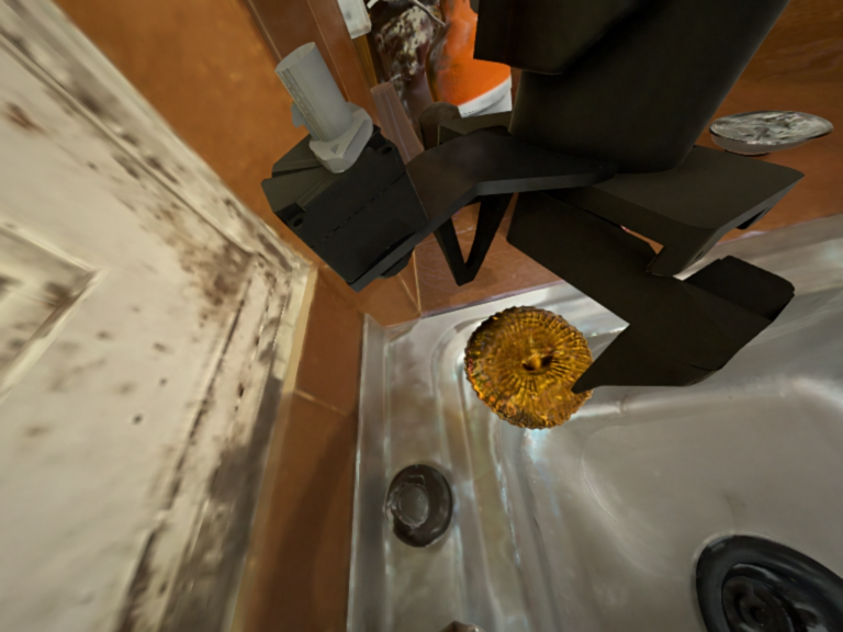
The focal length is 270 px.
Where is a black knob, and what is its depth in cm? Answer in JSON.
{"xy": [415, 512], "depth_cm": 16.5}
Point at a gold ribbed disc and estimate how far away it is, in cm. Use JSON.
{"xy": [525, 356], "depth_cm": 19.9}
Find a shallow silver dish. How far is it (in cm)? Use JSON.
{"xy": [777, 133], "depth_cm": 24.2}
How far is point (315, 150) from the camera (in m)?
0.05
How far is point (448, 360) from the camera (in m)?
0.24
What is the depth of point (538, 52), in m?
0.07
